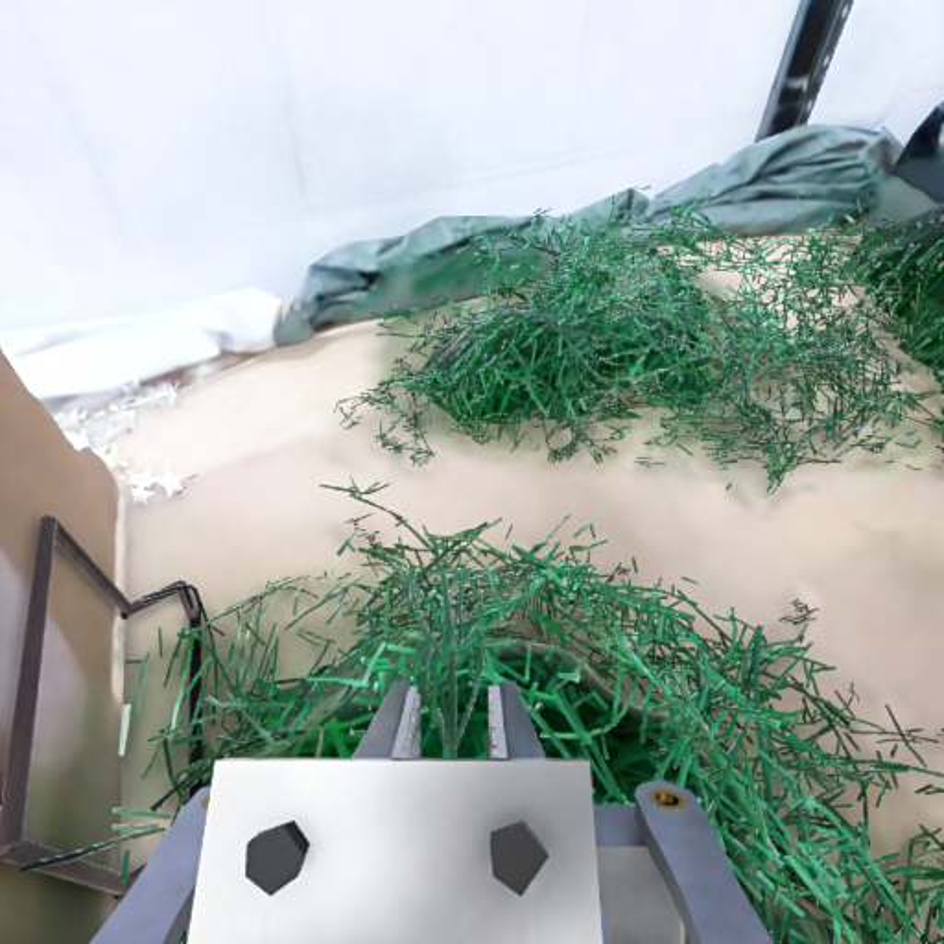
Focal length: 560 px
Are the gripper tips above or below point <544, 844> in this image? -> Above
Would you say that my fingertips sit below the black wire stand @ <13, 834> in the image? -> No
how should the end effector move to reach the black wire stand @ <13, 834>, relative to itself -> Left by 150 mm, then down by 51 mm, then forward by 28 mm
